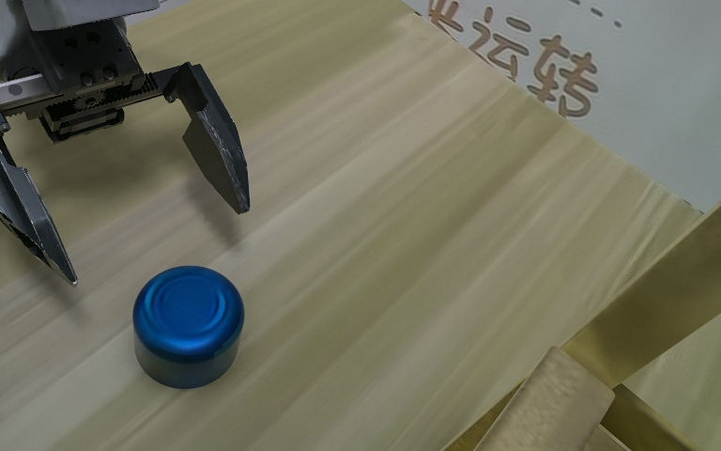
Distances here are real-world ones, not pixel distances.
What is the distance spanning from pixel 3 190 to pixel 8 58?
6.0 centimetres

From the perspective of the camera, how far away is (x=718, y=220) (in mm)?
149

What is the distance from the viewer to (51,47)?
27.5cm

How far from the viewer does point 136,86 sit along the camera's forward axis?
32.3 cm

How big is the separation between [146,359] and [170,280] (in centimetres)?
3.8

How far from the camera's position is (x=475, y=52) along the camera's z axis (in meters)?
0.57

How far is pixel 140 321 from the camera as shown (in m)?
0.30

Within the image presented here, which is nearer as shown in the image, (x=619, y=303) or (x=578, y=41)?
(x=619, y=303)

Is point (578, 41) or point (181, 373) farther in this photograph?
point (578, 41)

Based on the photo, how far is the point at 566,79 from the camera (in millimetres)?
526

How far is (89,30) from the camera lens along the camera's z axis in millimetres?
285

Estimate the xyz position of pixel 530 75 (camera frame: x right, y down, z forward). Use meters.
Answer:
(0.143, -0.126, 0.550)

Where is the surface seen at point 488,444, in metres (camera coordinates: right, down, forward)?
(0.035, 0.060, 0.177)

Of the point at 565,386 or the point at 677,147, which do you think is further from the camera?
the point at 677,147

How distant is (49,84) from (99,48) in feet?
0.09

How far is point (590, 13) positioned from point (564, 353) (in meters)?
0.35

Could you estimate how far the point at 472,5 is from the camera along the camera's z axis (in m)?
0.55
